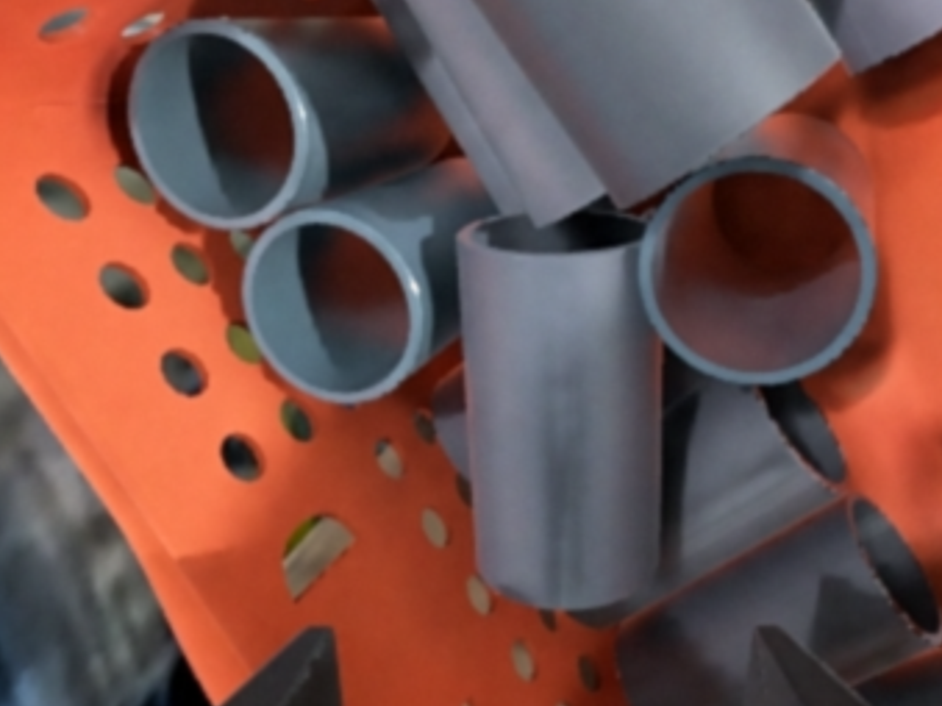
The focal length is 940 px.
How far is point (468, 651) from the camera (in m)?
0.164
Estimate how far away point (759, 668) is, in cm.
10.0
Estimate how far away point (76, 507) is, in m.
0.281
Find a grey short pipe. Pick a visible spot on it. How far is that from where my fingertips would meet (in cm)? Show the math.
Where the fingertips would meet: at (544, 669), depth ≈ 10.5 cm
Grey short pipe: at (554, 473), depth ≈ 13.6 cm
Ahead = object depth - fingertip depth = 13.6 - 10.5 = 3.1 cm
Right of the fingertips ≈ 0.1 cm
Down from the fingertips ≈ -1.7 cm
Straight-line distance = √(ahead² + right² + down²) = √(3.1² + 0.1² + (-1.7)²) = 3.5 cm
